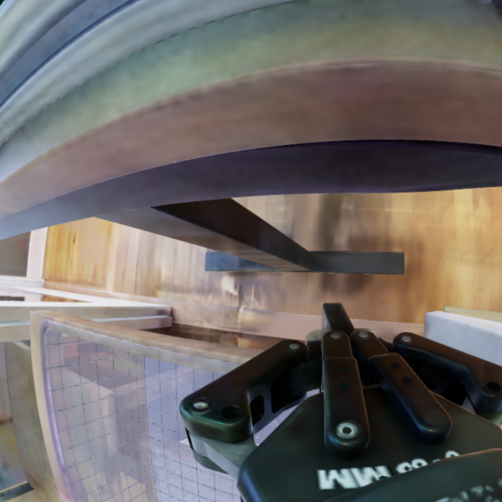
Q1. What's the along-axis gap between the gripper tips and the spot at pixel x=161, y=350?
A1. In the gripper's forward direction, the gap from the tips to the spot at pixel x=161, y=350 measures 4.8 centimetres.

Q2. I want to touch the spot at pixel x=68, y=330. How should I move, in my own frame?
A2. Your fingertips get to the spot at pixel x=68, y=330 if you move the hand 26.7 centimetres left, 6.6 centimetres down and 9.2 centimetres forward.

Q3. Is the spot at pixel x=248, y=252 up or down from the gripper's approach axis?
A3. In the gripper frame, the vertical direction toward the spot at pixel x=248, y=252 is down.

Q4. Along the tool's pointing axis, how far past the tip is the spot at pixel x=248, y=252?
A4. The approach-axis offset between the TCP and the spot at pixel x=248, y=252 is 31.5 centimetres.

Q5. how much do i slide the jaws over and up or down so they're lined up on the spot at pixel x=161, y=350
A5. The in-plane displacement between the gripper axis and the spot at pixel x=161, y=350 amounts to 12.8 centimetres left and 5.4 centimetres down.

